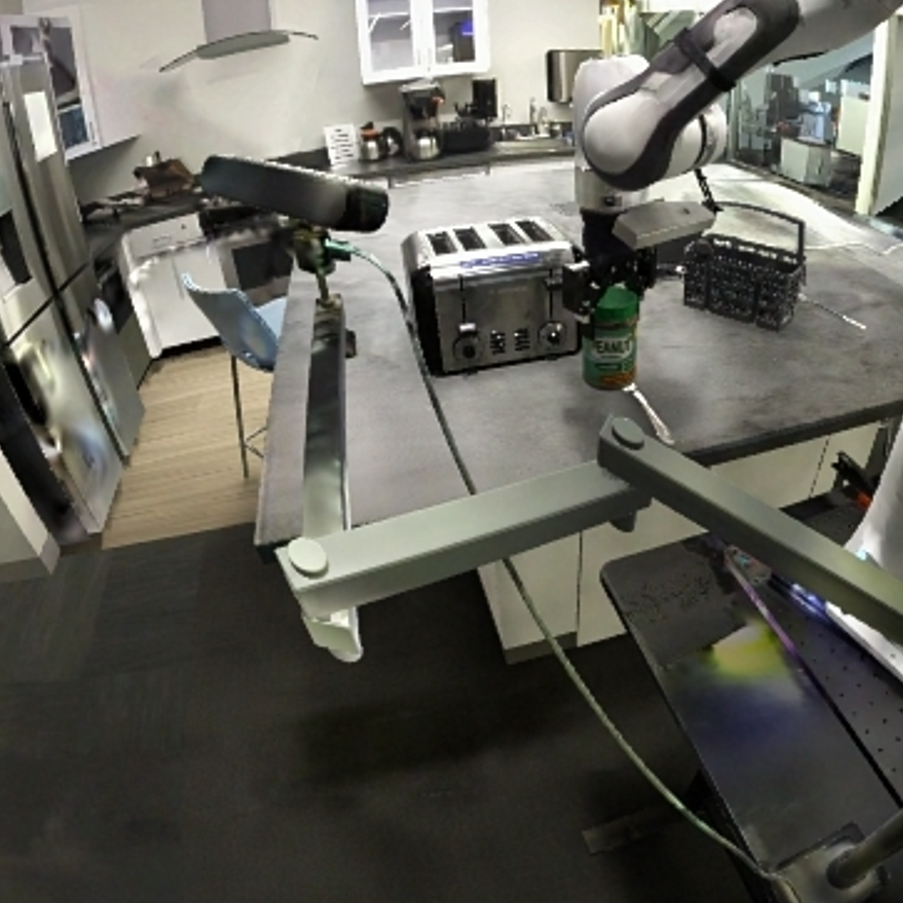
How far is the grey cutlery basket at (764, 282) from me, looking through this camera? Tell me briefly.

104.1 cm from the camera.

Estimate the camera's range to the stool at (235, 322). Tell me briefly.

The camera is 162.8 cm from the stool at (235, 322).

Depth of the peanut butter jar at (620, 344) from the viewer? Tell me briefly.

Somewhere near 76.9 cm.

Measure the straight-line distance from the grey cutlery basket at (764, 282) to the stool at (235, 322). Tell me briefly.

I'd say 142.0 cm.

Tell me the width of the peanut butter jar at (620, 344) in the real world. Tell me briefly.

I'd estimate 7.1 cm.

